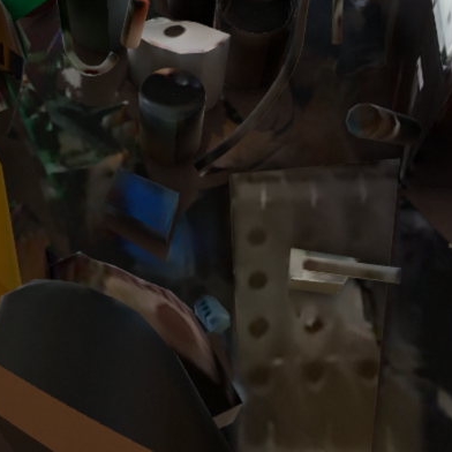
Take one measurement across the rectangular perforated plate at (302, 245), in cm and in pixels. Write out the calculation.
True span ~ 20.3 cm
Edges: (314, 166), (317, 444)
Apparent span = sqrt((317 - 314)**2 + (444 - 166)**2) = 278 px
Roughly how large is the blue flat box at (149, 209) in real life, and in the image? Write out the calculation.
True span ~ 5.4 cm
Edges: (107, 191), (172, 219)
Apparent span = sqrt((172 - 107)**2 + (219 - 191)**2) = 71 px
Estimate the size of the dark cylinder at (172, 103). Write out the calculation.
True span ~ 7.7 cm
Edges: (172, 68), (172, 164)
Apparent span = 164 - 68 = 96 px
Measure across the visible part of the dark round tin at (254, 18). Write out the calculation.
True span ~ 6.0 cm
Edges: (215, 9), (290, 28)
Apparent span = sqrt((290 - 215)**2 + (28 - 9)**2) = 77 px
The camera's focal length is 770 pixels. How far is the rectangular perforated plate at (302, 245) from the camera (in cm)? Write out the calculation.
Depth = focal length * true span / apparent span = 770 * 20.3 / 278 = 56.2 cm
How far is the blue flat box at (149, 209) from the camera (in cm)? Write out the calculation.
Depth = focal length * true span / apparent span = 770 * 5.4 / 71 = 58.6 cm
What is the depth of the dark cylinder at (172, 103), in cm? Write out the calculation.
Depth = focal length * true span / apparent span = 770 * 7.7 / 96 = 61.8 cm
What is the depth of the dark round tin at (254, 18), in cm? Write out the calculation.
Depth = focal length * true span / apparent span = 770 * 6.0 / 77 = 60.0 cm
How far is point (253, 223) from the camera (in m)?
0.575
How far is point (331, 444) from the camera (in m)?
0.503
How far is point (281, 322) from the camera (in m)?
0.541
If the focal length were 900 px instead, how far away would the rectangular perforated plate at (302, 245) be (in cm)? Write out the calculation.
Depth = focal length * true span / apparent span = 900 * 20.3 / 278 = 65.7 cm
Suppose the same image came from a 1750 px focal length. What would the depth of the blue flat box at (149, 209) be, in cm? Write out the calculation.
Depth = focal length * true span / apparent span = 1750 * 5.4 / 71 = 133.1 cm
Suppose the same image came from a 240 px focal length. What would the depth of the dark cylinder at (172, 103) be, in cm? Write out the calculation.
Depth = focal length * true span / apparent span = 240 * 7.7 / 96 = 19.2 cm
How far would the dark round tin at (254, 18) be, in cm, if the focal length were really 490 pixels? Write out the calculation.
Depth = focal length * true span / apparent span = 490 * 6.0 / 77 = 38.2 cm
